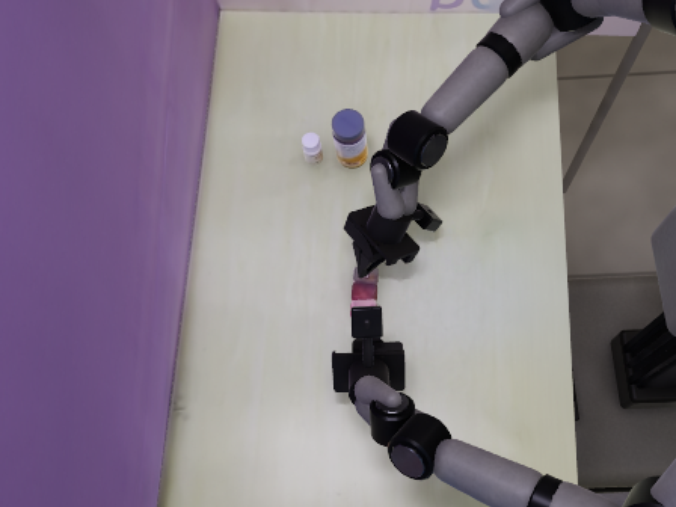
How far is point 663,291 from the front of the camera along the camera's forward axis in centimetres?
107.7

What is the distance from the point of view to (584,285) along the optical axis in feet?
5.760

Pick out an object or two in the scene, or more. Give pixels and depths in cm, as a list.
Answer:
- pill bottle (355, 150): 123.2 cm

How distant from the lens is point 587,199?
204.9 centimetres

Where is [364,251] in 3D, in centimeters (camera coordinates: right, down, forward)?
(3.9, -0.3, 110.8)

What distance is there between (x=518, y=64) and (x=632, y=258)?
113.1cm

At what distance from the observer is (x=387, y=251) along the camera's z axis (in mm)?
1083

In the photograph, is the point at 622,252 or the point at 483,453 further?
the point at 622,252

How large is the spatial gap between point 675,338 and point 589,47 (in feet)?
3.752

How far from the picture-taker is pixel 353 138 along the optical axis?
119.8cm

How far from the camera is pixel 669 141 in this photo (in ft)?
6.889

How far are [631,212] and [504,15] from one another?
1175 millimetres

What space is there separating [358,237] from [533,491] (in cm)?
44.3

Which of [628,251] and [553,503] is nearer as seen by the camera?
[553,503]

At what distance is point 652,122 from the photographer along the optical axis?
6.964 feet

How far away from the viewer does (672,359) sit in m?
1.376

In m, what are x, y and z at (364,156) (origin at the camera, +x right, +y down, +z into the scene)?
(0.045, -0.162, 1.271)

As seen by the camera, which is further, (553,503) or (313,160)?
(313,160)
